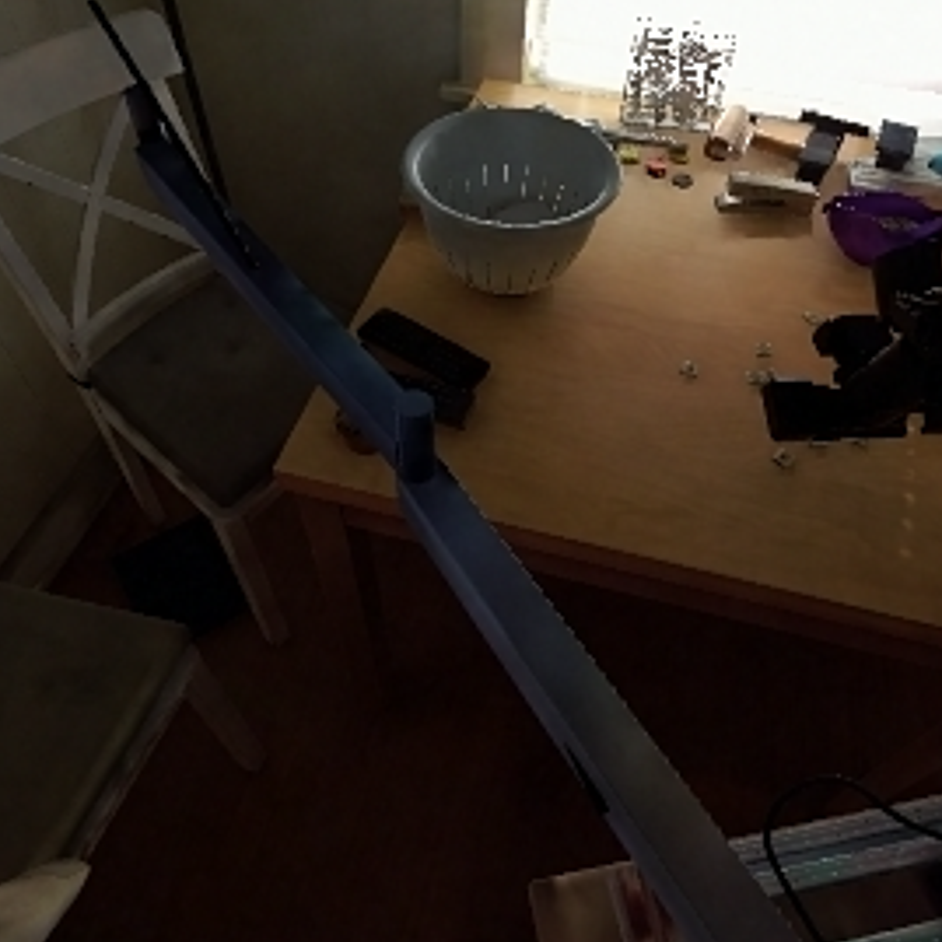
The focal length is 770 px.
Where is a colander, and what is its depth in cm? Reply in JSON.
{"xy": [463, 239], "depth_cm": 88.6}
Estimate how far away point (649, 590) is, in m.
0.837
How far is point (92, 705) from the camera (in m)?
0.898
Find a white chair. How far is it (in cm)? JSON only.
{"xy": [1, 765], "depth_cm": 85.6}
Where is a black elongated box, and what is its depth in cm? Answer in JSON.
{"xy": [418, 348], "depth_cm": 90.8}
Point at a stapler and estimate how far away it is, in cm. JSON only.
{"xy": [765, 197], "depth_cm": 111.2}
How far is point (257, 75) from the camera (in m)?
1.540
